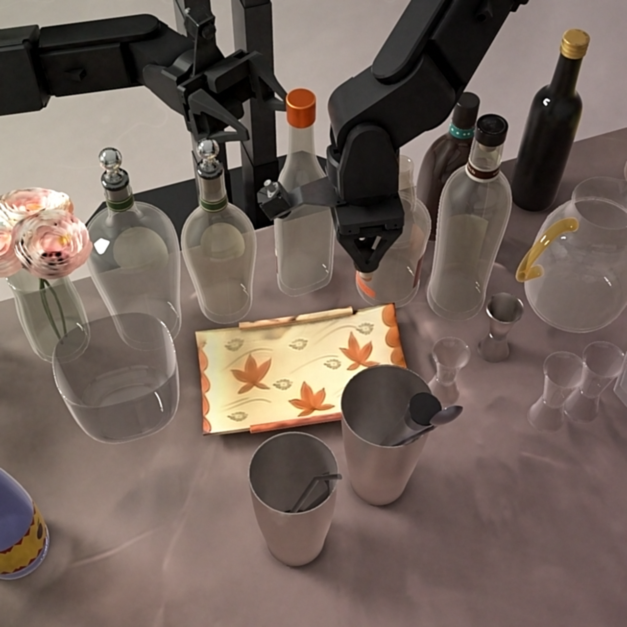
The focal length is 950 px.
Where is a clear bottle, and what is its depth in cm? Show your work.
Location: (215, 262)
Edges: (182, 253), (256, 241)
Span in pixels = sqrt((256 - 182)**2 + (253 - 241)**2) = 75 px
True span ~ 8.5 cm
Depth = focal length * true span / span in pixels = 950 * 8.5 / 75 = 107.7 cm
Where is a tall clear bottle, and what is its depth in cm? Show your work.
Location: (477, 246)
Edges: (436, 223), (503, 236)
Span in pixels = sqrt((503 - 436)**2 + (236 - 223)**2) = 68 px
True span ~ 7.5 cm
Depth = focal length * true span / span in pixels = 950 * 7.5 / 68 = 104.8 cm
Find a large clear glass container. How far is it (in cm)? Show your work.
Location: (118, 397)
Edges: (103, 317), (133, 440)
Span in pixels = sqrt((133 - 103)**2 + (440 - 317)**2) = 127 px
True span ~ 14.1 cm
Depth = focal length * true span / span in pixels = 950 * 14.1 / 127 = 105.5 cm
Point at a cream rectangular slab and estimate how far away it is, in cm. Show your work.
Location: (300, 361)
Edges: (201, 384), (403, 354)
Span in pixels = sqrt((403 - 201)**2 + (384 - 354)**2) = 204 px
True span ~ 24.2 cm
Depth = focal length * true span / span in pixels = 950 * 24.2 / 204 = 112.7 cm
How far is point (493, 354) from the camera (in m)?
1.15
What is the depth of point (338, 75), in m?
2.77
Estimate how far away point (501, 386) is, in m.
1.14
